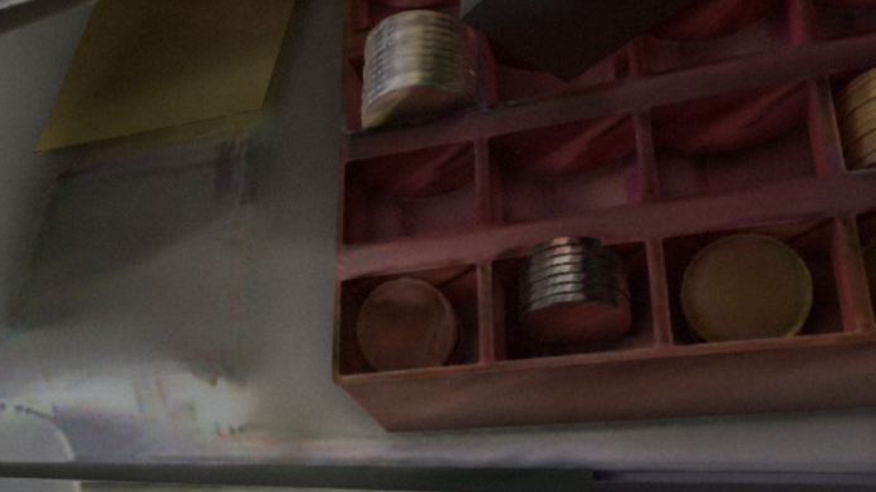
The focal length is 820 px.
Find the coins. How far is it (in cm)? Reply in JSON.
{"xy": [441, 45], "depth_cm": 15.8}
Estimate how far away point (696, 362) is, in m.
0.13
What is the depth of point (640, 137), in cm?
14.4
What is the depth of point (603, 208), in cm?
14.2
